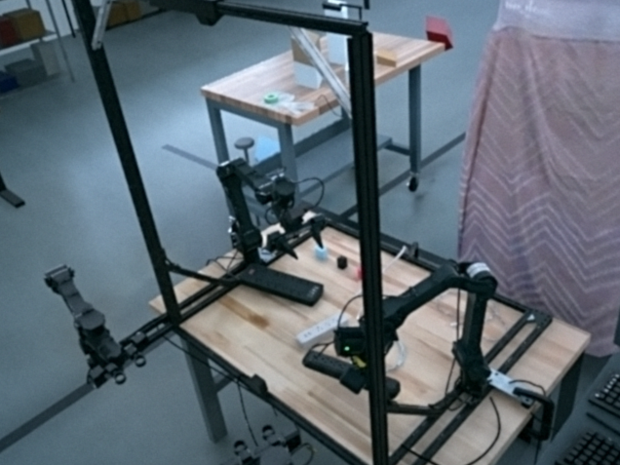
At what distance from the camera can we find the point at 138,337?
1729mm

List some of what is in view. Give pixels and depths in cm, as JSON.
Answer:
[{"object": "white power strip", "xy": [302, 340], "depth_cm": 187.9}, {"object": "large black power strip", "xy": [313, 292], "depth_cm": 206.5}]

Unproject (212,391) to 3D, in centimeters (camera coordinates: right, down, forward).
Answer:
(-38.5, 62.4, 242.7)

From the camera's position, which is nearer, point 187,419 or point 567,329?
point 567,329

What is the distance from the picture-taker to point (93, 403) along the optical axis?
2.81 m

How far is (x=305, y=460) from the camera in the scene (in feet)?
8.04

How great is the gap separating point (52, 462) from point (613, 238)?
2.37 metres

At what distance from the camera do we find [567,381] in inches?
86.24

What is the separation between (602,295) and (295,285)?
3.828 ft

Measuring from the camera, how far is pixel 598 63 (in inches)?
79.79

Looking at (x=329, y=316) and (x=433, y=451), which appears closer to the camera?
(x=433, y=451)

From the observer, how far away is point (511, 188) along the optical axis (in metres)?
2.40

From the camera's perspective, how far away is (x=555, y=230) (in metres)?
2.33

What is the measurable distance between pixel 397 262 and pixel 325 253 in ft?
0.86

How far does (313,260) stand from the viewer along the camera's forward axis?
7.424 ft

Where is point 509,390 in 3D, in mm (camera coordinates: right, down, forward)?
(532, 421, 1653)

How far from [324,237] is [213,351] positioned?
67.8 cm

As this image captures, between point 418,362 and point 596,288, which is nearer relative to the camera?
point 418,362
